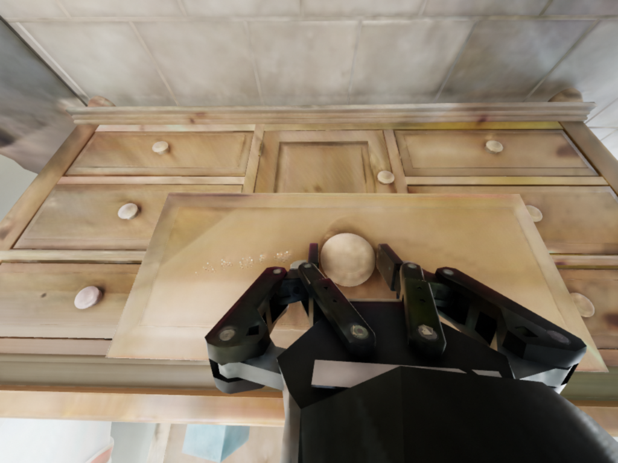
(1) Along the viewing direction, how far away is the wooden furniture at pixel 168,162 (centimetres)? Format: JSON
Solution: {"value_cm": 59.9}
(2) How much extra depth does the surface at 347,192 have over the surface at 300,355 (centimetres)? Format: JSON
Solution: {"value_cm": 47.3}
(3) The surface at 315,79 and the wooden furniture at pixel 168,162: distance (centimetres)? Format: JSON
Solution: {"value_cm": 53.4}
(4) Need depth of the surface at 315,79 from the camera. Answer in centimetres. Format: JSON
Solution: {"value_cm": 66.0}
